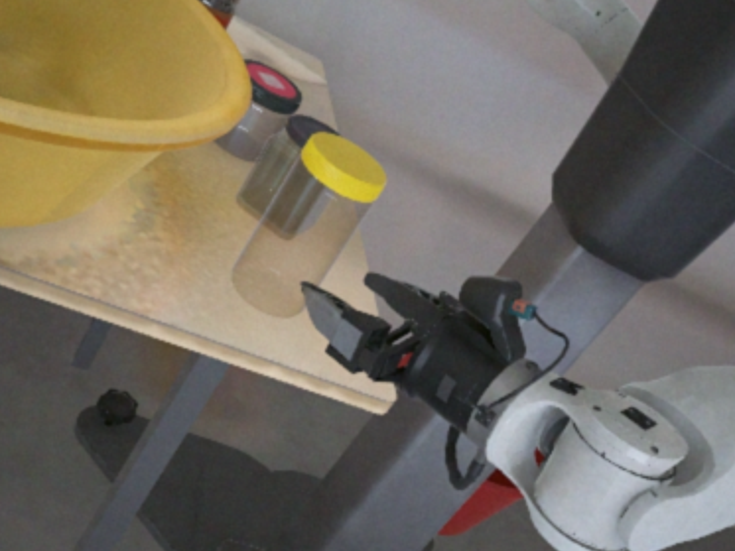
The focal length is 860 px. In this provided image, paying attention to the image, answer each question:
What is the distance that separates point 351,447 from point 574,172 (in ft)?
1.50

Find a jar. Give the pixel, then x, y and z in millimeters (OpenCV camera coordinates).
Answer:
(312, 231), at (-45, -36, 699)

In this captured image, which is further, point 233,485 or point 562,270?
point 233,485

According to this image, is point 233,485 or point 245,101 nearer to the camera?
point 245,101

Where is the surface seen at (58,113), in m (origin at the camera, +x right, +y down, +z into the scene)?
(-0.189, -0.099, 0.528)

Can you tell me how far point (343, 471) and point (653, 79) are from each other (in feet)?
1.96

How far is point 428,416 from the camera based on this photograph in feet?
3.10

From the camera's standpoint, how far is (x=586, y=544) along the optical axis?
0.56m

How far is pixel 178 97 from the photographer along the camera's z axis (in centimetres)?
77.9

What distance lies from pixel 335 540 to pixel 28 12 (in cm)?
67.8

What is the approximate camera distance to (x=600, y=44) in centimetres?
111.9

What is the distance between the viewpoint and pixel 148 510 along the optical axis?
1.33m

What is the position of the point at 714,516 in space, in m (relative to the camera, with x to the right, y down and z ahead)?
(0.231, 0.161, 0.565)

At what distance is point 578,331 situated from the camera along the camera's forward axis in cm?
89.5

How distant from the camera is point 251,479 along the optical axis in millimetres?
1495

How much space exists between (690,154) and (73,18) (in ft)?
1.98

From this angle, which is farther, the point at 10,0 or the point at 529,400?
the point at 10,0

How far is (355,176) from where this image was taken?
682 mm
